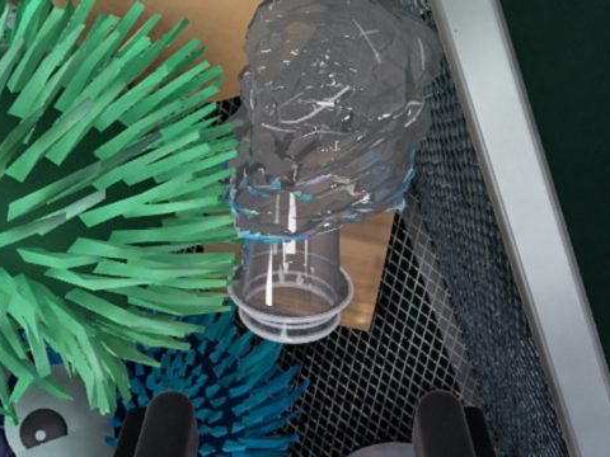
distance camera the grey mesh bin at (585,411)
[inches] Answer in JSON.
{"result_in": 4}
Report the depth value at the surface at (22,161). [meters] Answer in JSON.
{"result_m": 0.10}
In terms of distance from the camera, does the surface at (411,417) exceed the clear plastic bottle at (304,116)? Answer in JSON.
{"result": true}
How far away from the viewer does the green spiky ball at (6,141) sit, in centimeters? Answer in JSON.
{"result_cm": 9}
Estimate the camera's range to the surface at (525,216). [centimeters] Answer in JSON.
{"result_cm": 11}
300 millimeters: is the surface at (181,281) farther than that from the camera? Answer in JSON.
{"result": false}
